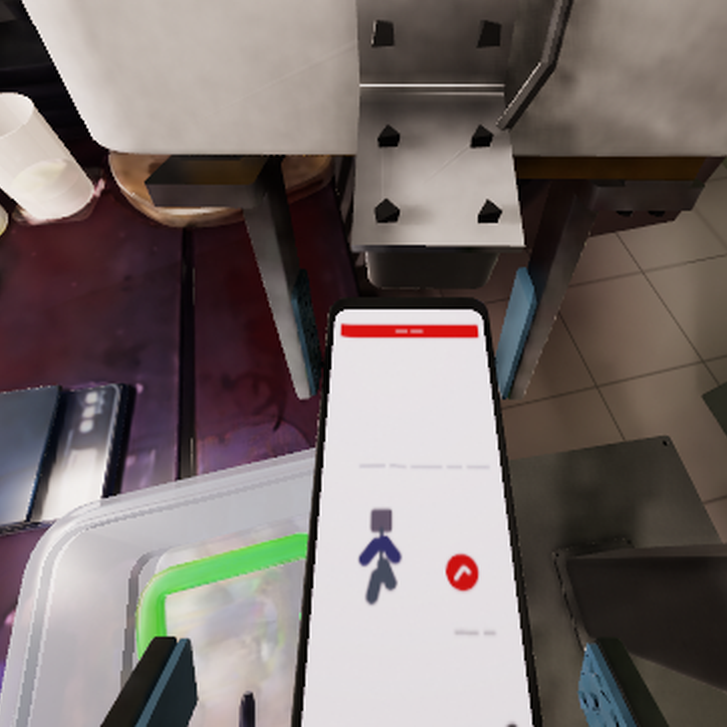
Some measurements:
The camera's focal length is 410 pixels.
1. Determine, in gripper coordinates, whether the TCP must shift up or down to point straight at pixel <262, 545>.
down
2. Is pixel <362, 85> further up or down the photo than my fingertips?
up
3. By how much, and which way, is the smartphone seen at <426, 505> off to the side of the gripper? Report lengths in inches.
right by 0.6 inches
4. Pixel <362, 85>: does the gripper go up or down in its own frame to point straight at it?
up
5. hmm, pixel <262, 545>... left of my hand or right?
left
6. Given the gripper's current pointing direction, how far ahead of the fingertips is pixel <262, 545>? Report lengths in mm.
132 millimeters
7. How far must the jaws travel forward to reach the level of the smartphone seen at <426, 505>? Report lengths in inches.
2.0 inches
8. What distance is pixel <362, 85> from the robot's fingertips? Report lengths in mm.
131 millimeters
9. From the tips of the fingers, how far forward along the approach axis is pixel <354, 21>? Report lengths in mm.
9 millimeters
